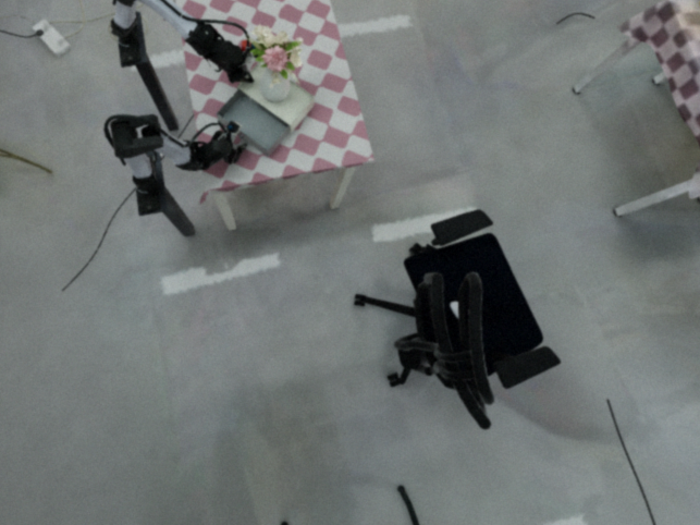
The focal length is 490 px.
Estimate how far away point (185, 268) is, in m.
2.371
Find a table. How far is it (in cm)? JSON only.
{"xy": [675, 31], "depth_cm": 209.0}
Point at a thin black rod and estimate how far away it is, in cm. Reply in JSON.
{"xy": [416, 522], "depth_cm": 207.1}
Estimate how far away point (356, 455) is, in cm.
218.2
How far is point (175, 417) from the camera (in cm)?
217.7
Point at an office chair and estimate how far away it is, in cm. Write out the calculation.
Location: (500, 334)
Opposite edges: (399, 356), (523, 295)
Size in the image = √((523 − 399)² + (356 − 295)²) = 138 px
Real size ≈ 55.4 cm
Depth = focal length × real size / size in the image = 490 × 55.4 / 138 = 196.7 cm
